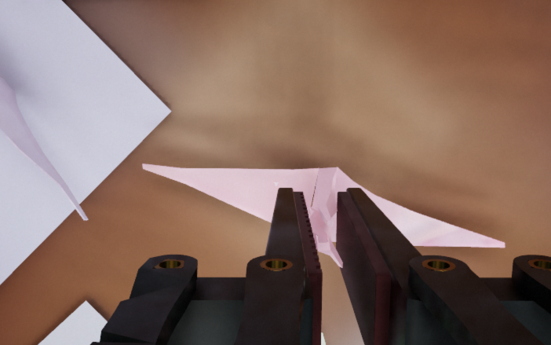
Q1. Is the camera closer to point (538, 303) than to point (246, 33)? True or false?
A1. true

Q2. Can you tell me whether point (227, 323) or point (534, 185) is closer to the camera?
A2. point (227, 323)

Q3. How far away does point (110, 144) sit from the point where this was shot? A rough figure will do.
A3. approx. 10 inches

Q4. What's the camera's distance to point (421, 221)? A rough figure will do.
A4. approx. 9 inches

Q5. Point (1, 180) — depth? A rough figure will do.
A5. approx. 10 inches

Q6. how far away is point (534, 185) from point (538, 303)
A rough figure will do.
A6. approx. 6 inches

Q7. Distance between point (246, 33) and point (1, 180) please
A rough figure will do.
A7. approx. 5 inches

